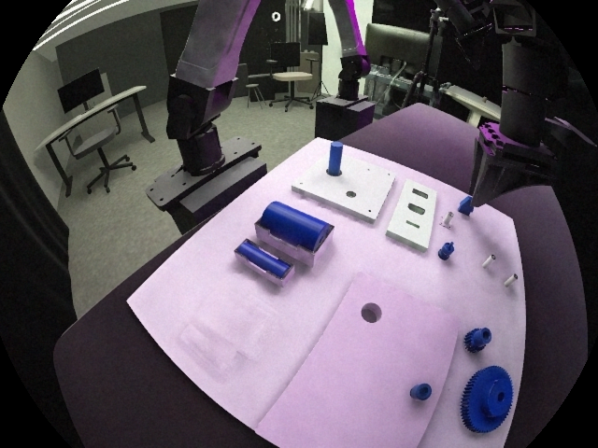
Input: More than 40 centimeters between the camera and the thick blue cylinder located at (305, 231)?
Output: no
Input: i need the depth for the small blue gear located at (472, 343)
Measure in centimetres.
Output: 12.7 centimeters
Input: Say how far the large blue gear located at (477, 394) is from the light stand located at (434, 25). Measure in centimetres.
Output: 119.6 centimeters
Input: How far would I have to move to get from the thick blue cylinder located at (305, 231) to the blue peg located at (334, 161) in a straight line in centimetres?
Output: 12.3 centimeters
Input: In this picture, how far from the camera is the blue peg located at (334, 161) in centimetres?
Output: 26.7 centimeters
